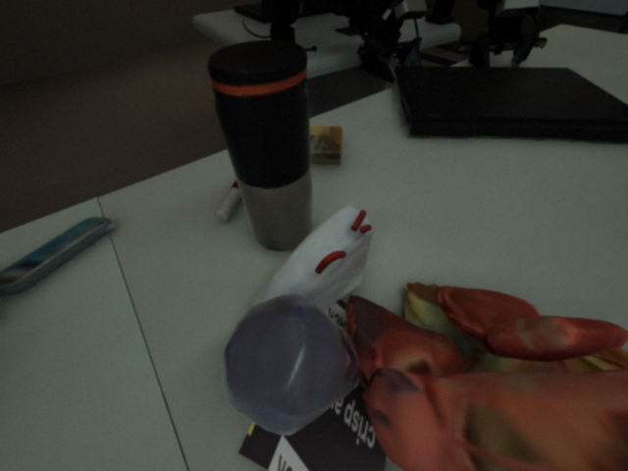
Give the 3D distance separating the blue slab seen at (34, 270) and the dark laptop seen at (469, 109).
61.0 centimetres
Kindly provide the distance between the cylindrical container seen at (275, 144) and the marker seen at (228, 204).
15.2 centimetres
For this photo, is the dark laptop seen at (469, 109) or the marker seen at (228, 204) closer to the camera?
the marker
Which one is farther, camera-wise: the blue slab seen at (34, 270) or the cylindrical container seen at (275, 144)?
the blue slab
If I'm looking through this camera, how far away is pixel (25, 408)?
20.3 centimetres
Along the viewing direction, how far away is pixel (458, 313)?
18.0 centimetres
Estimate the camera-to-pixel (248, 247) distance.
30.0 centimetres
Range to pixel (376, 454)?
17.9 centimetres
